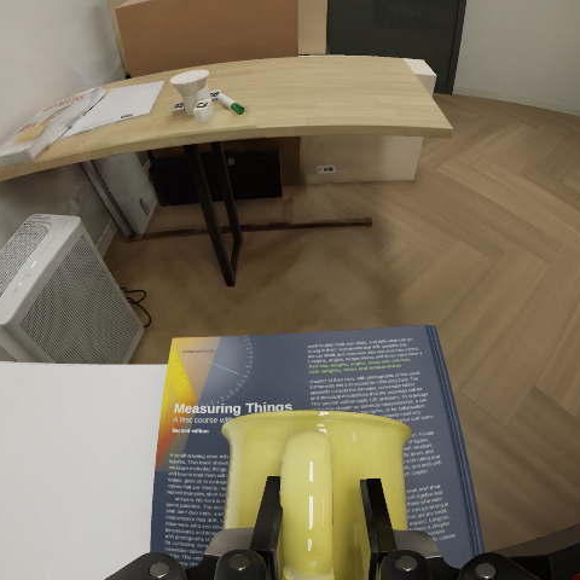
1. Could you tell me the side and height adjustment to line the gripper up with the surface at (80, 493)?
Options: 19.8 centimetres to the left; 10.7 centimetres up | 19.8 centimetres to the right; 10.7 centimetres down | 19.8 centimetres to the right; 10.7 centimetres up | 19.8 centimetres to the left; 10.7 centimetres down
19.8 centimetres to the left; 10.7 centimetres down
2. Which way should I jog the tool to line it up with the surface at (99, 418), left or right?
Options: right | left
left
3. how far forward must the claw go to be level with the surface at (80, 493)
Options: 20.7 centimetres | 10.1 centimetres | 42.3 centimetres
10.1 centimetres
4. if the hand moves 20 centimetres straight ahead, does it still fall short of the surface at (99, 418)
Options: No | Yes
No
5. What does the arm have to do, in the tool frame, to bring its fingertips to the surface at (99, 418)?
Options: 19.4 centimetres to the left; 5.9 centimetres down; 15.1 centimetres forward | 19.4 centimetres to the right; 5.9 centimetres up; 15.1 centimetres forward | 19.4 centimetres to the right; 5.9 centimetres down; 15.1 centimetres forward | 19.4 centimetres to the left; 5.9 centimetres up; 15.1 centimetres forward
19.4 centimetres to the left; 5.9 centimetres down; 15.1 centimetres forward
